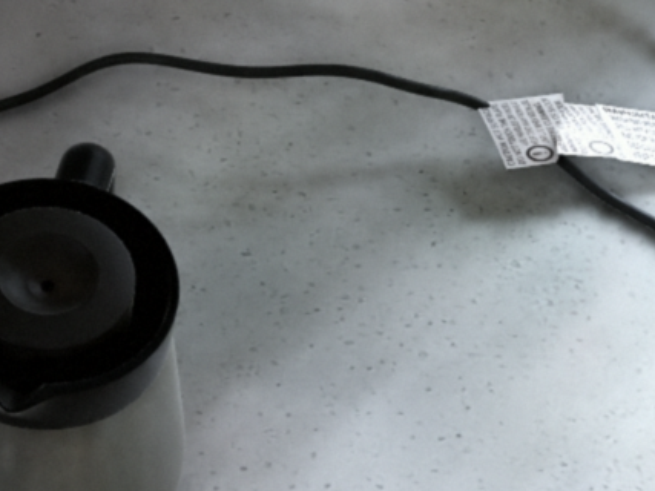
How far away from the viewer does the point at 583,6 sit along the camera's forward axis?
2095 mm

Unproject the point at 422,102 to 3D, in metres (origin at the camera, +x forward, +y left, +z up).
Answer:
(2.039, -0.056, 0.085)

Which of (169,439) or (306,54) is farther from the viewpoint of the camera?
(306,54)

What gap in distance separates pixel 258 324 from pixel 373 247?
0.286 ft

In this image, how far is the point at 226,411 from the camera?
189.6cm

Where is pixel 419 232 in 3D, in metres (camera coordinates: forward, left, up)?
(1.982, -0.053, 0.007)

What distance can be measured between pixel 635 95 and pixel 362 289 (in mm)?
225

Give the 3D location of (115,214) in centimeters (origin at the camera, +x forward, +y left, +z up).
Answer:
(176.3, 10.8, 1.6)

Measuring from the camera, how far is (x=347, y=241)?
6.473 ft

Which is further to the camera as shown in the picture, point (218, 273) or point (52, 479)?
point (218, 273)

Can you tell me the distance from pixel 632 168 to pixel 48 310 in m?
0.455

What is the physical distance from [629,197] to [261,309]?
9.22 inches

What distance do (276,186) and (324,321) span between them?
0.319ft

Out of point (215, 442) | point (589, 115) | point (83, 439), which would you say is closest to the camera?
point (83, 439)

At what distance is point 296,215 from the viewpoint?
198.0cm

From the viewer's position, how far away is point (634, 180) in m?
2.020

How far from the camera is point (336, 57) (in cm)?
205.3

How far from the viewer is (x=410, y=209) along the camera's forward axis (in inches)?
78.39

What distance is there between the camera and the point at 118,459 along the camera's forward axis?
1750 millimetres

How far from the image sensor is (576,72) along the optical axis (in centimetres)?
206.4

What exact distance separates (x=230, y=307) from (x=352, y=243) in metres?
0.085

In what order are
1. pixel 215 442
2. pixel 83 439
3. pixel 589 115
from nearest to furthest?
pixel 83 439 < pixel 215 442 < pixel 589 115

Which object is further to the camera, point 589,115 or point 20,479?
point 589,115
